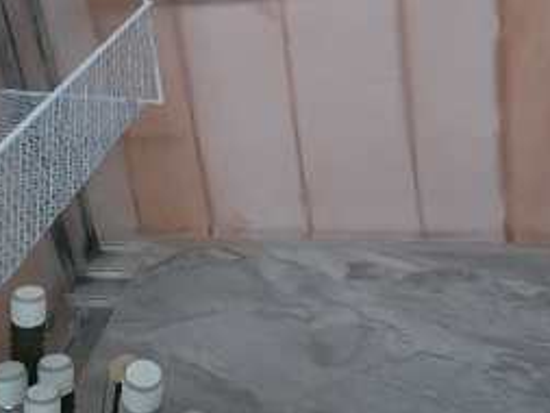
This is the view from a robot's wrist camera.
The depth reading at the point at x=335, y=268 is 0.450m.
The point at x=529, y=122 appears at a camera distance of 0.456m.
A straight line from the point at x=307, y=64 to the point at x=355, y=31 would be 0.035m long.
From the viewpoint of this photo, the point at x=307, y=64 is 0.460m away.
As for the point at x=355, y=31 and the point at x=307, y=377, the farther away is the point at x=355, y=31.
